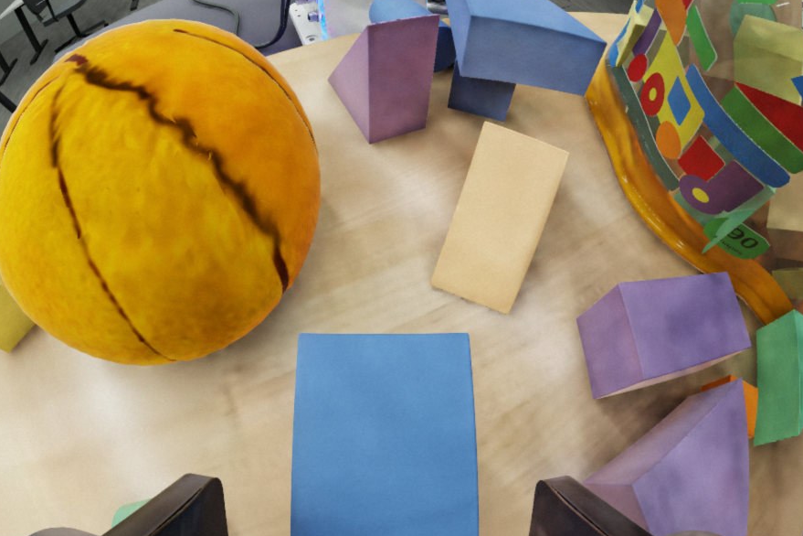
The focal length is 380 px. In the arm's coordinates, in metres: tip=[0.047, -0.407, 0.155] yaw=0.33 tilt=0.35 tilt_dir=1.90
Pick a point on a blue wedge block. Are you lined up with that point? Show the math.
Blue wedge block: pixel (491, 11)
Where the gripper would land: (376, 490)
Offset right in the image: about 0.056 m
Offset up in the image: about 0.195 m
Image right, in the arm's axes = (cos(yaw), sin(yaw)) = (cos(0.33), sin(0.33)) = (0.946, 0.324)
Image up, in the arm's axes = (-sin(yaw), cos(yaw)) = (-0.324, 0.946)
Move = offset right * image right + offset up * image up = 0.056 * (0.946, 0.324) + 0.195 * (-0.324, 0.946) = (-0.010, 0.203) m
New position = tip + move = (0.047, -0.407) + (-0.010, 0.203) = (0.037, -0.204) m
Length of the move = sqrt((-0.010)^2 + 0.203^2) = 0.203 m
Lined up (within 0.02 m)? 0.203 >= 0.02, so no
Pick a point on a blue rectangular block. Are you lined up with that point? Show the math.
Blue rectangular block: pixel (355, 392)
Where the gripper would land: (376, 490)
Offset right in the image: about -0.004 m
Offset up in the image: about 0.027 m
Image right, in the arm's axes = (cos(yaw), sin(yaw)) = (cos(0.33), sin(0.33)) = (0.946, 0.324)
Image up, in the arm's axes = (-sin(yaw), cos(yaw)) = (-0.324, 0.946)
Move = offset right * image right + offset up * image up = -0.004 * (0.946, 0.324) + 0.027 * (-0.324, 0.946) = (-0.013, 0.024) m
New position = tip + move = (0.047, -0.407) + (-0.013, 0.024) = (0.034, -0.383) m
Length of the move = sqrt((-0.013)^2 + 0.024^2) = 0.027 m
Lined up (within 0.02 m)? 0.027 >= 0.02, so no
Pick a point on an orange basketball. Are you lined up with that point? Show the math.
Orange basketball: pixel (170, 257)
Where the gripper would land: (376, 490)
Offset right in the image: about -0.051 m
Offset up in the image: about 0.057 m
Image right, in the arm's axes = (cos(yaw), sin(yaw)) = (cos(0.33), sin(0.33)) = (0.946, 0.324)
Image up, in the arm's axes = (-sin(yaw), cos(yaw)) = (-0.324, 0.946)
Move = offset right * image right + offset up * image up = -0.051 * (0.946, 0.324) + 0.057 * (-0.324, 0.946) = (-0.067, 0.037) m
New position = tip + move = (0.047, -0.407) + (-0.067, 0.037) = (-0.020, -0.370) m
Length of the move = sqrt((-0.067)^2 + 0.037^2) = 0.077 m
Lined up (within 0.02 m)? 0.077 >= 0.02, so no
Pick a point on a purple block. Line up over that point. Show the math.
Purple block: pixel (364, 77)
Where the gripper would land: (376, 490)
Offset right in the image: about -0.006 m
Offset up in the image: about 0.177 m
Image right, in the arm's axes = (cos(yaw), sin(yaw)) = (cos(0.33), sin(0.33)) = (0.946, 0.324)
Image up, in the arm's axes = (-sin(yaw), cos(yaw)) = (-0.324, 0.946)
Move = offset right * image right + offset up * image up = -0.006 * (0.946, 0.324) + 0.177 * (-0.324, 0.946) = (-0.063, 0.165) m
New position = tip + move = (0.047, -0.407) + (-0.063, 0.165) = (-0.016, -0.242) m
Length of the move = sqrt((-0.063)^2 + 0.165^2) = 0.177 m
Lined up to begin with (within 0.02 m)? 0.177 >= 0.02, so no
